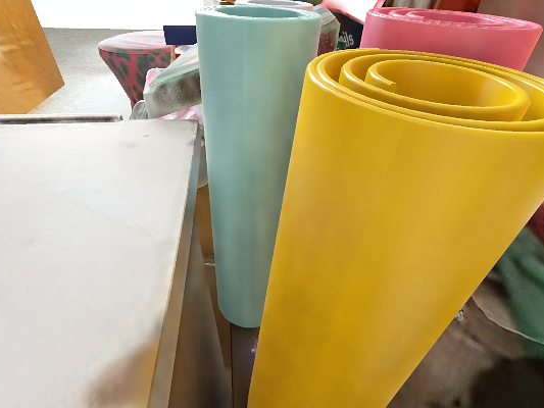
depth check: the yellow paper roll near (444, 186) vs the point at (64, 191), which is farther Probably the point at (64, 191).
Depth-wise, the point at (346, 262) or the point at (103, 169): which comes first? The point at (346, 262) is closer to the camera.
Calculate the distance from the point at (346, 262) to the yellow paper roll near (444, 186). [centimetres] Roughly is fine. Close to 3 cm.
Which one is farther, camera-wise: the point at (147, 391) or the point at (289, 13)? It's the point at (289, 13).
Checking: how far is the point at (376, 282) from my camera right now (centimetres)? Roughly is fine. It's roughly 7 cm from the lens.
What distance is the point at (535, 234) from the camera at (centimetres)? Roughly is fine. 17 cm or so.
how far is it the point at (535, 234) to the point at (289, 13)
[centimetres] Roughly is fine. Straight line: 19 cm.
